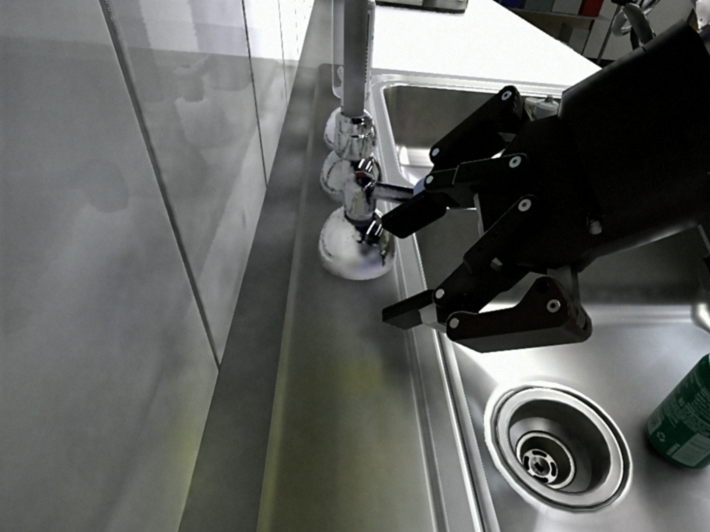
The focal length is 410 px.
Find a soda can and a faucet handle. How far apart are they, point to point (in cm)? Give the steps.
Soda can: pixel (690, 419), depth ≈ 33.1 cm
Faucet handle: pixel (358, 203), depth ≈ 27.1 cm
Difference across the image ≈ 30.4 cm
Depth difference = 33.1 − 27.1 = 6.0 cm
Total distance = √(difference across the image² + depth difference²) = √(30.4² + 6.0²) = 31.0 cm
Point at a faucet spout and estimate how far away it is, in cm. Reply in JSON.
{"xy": [351, 35], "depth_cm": 29.7}
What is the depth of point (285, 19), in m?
0.501
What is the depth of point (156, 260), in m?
0.147
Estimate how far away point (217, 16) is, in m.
0.221
